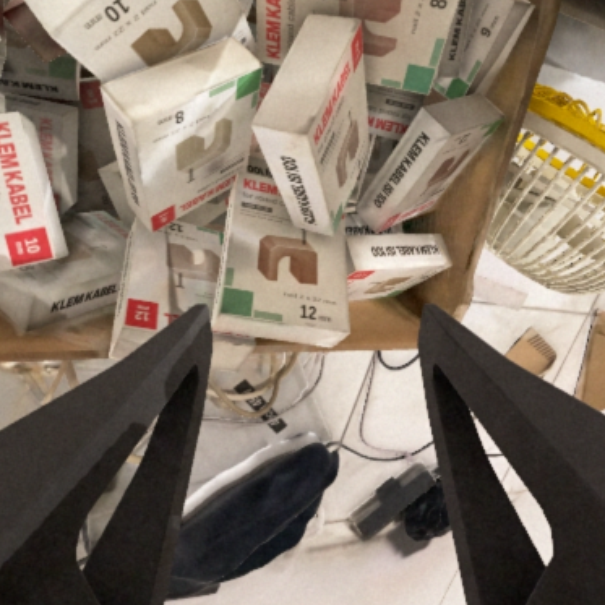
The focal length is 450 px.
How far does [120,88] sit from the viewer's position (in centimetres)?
16.5

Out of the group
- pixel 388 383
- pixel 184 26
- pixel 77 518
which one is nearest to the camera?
pixel 77 518

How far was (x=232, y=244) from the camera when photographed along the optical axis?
0.230 metres

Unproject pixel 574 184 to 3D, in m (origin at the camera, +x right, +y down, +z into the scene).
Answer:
(0.188, -0.084, 0.289)

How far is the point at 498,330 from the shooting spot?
0.683 m

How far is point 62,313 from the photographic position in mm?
245

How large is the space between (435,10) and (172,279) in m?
0.183

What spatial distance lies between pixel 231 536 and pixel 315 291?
41.5 cm

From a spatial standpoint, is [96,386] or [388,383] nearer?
[96,386]

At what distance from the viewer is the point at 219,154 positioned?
0.726 ft

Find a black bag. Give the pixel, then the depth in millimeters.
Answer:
[223, 527], 540 millimeters

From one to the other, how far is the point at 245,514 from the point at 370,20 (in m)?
0.507

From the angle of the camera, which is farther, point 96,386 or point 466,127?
point 466,127

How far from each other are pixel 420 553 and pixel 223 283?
2.880 feet

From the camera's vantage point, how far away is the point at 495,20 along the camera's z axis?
0.740 ft

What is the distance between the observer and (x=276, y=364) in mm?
493

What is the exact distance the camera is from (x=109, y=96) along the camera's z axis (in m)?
0.164

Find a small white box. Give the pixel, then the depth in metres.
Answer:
(325,88), 0.165 metres

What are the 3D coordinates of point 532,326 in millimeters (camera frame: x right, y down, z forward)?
(368, 30, 710)
